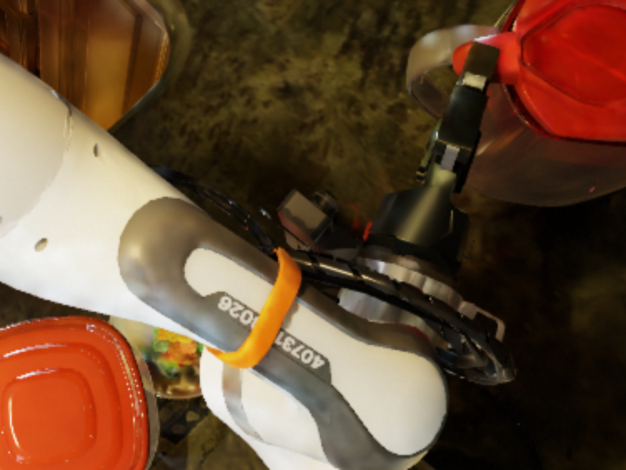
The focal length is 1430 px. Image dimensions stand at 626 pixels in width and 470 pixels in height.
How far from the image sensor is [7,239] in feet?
2.543

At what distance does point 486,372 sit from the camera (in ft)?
2.973

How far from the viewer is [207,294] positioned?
80.2 cm

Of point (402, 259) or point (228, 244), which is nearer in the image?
point (228, 244)

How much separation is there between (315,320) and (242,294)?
5.4 centimetres

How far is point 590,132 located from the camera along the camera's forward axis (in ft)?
3.506

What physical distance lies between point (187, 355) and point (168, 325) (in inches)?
18.39

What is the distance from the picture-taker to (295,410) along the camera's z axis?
34.90 inches

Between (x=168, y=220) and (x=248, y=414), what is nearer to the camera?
(x=168, y=220)

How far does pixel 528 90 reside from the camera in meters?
1.070

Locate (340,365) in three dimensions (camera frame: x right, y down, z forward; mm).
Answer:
(16, 77, 852)

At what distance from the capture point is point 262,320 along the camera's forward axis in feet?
2.676

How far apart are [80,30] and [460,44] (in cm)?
72.9

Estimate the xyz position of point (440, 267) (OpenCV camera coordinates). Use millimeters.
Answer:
(90, 23, 1017)

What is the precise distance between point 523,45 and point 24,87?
44.4cm

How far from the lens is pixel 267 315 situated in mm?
817

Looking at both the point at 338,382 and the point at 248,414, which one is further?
the point at 248,414
